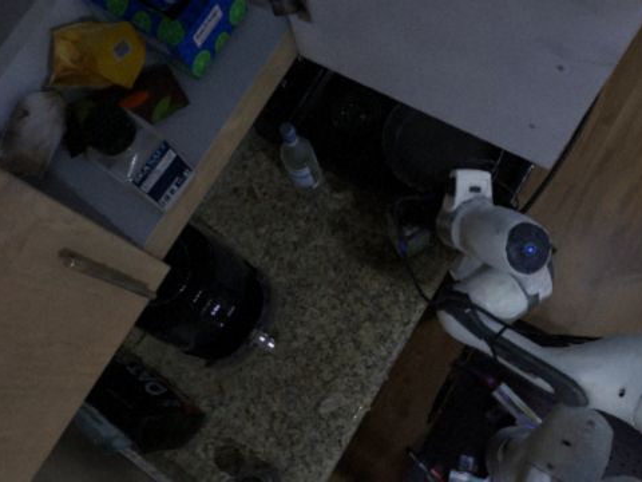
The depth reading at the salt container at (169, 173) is 27.9 in.
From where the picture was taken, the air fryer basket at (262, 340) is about 47.1 in away.
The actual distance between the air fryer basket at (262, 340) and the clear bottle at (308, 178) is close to 15.5 in.
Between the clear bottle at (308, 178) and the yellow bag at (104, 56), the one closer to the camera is the yellow bag.
